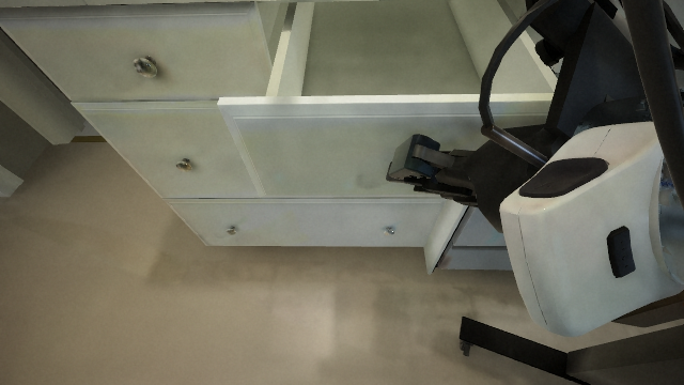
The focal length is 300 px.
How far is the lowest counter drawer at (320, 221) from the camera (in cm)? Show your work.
Physical size ≈ 73.7 cm
Edges: (183, 221), (435, 221)
Size in pixels = 435 − 183 = 252 px
Depth = focal length × physical size ÷ size in pixels = 300 × 73.7 ÷ 252 = 87.7 cm
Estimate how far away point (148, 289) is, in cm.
104.3
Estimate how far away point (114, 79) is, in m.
0.49
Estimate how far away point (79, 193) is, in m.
1.29
